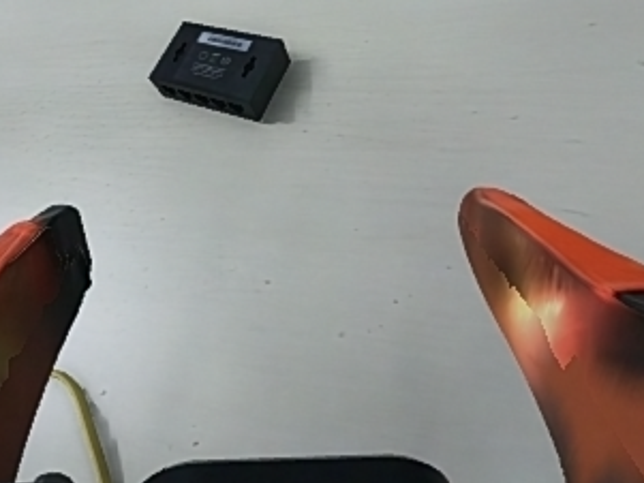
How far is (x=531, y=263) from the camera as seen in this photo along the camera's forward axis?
0.106 m

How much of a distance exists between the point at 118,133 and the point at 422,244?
223 millimetres

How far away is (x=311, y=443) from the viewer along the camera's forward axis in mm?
250

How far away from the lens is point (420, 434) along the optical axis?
0.244m

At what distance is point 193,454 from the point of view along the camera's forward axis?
0.845 feet

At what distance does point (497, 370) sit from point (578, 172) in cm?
11.2

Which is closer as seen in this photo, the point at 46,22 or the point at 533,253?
the point at 533,253

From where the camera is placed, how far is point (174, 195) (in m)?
0.307

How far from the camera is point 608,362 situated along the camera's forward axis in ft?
0.281

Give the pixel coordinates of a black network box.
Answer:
[227, 58]

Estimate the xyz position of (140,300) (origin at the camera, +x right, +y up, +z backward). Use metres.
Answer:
(-0.109, -0.032, -0.289)

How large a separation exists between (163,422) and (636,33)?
0.341 metres

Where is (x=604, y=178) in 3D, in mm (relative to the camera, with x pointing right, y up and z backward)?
(143, 36, -264)

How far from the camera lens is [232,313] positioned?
277mm

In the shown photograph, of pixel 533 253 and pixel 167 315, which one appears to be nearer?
pixel 533 253

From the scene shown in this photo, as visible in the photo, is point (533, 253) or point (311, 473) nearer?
point (311, 473)

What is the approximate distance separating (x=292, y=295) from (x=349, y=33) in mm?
184

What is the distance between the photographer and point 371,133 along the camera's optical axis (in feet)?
0.972
